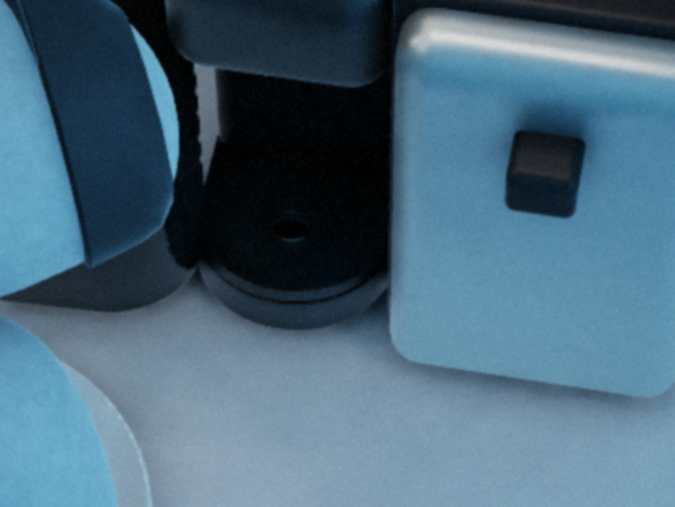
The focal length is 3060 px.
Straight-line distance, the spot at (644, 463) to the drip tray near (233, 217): 0.9 ft.
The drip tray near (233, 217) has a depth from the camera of 6.0 ft.
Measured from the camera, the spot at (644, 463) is 5.8 ft away.
